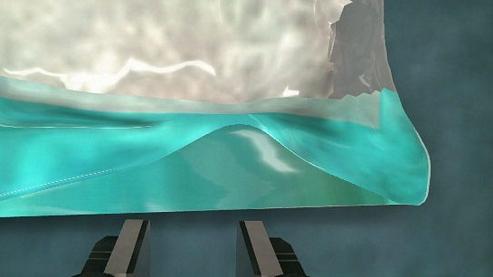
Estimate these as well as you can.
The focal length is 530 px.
1. left or right for the surface at <376, 124>
right
2. How far do you have to raise or lower the gripper, in its own frame, to point straight at the surface at <376, 124>?
up by 3.6 cm
3. In your own frame, how far and which ways do you need to move to touch the surface at <428, 44>?
right by 8.9 cm / up by 5.8 cm / forward by 6.0 cm
4. Please tell me how far I should go up or down in the gripper's own frame to center on the surface at <412, 46>.
up by 5.8 cm
